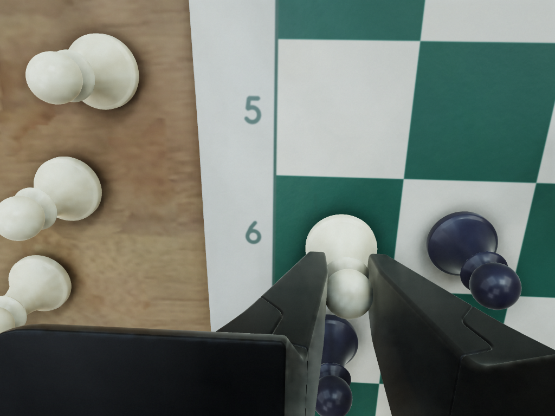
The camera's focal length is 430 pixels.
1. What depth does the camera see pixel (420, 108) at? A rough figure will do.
~12cm
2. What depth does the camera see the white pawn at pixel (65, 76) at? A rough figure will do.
~10cm
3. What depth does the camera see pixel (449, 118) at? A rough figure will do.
~12cm
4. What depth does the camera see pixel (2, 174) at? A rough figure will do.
~14cm
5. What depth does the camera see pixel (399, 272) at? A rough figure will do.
~9cm
